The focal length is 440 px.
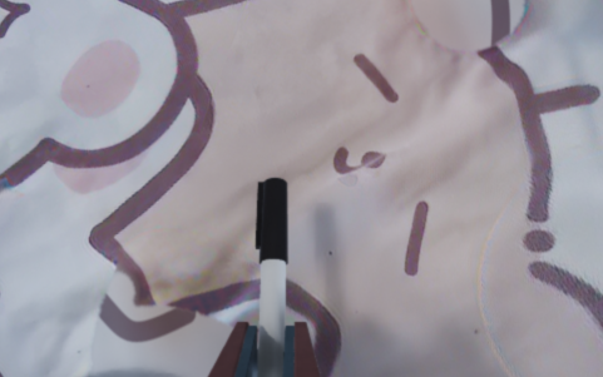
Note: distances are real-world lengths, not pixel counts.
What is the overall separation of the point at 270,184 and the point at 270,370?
0.224 feet

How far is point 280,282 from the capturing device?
0.16 meters

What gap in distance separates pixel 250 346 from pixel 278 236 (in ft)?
0.14

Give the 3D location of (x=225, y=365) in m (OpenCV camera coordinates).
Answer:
(-0.021, 0.048, 0.119)

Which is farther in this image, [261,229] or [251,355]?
[261,229]

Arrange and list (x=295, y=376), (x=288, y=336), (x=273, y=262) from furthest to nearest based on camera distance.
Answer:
1. (x=273, y=262)
2. (x=288, y=336)
3. (x=295, y=376)

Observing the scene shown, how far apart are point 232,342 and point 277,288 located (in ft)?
0.09

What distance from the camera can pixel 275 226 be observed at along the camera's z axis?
16.6 centimetres

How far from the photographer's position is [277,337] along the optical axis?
14.9 cm

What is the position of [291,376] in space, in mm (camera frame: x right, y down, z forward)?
(-3, 49, 115)

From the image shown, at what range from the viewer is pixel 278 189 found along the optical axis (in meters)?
0.17

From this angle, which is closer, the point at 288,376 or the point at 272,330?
the point at 288,376

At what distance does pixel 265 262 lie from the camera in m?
0.16

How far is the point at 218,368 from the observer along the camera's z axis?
0.383 feet

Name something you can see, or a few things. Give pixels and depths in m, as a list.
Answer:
- black white marker pen (270, 331): 0.150 m

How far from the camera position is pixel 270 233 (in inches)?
6.47

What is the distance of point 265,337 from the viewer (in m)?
0.15
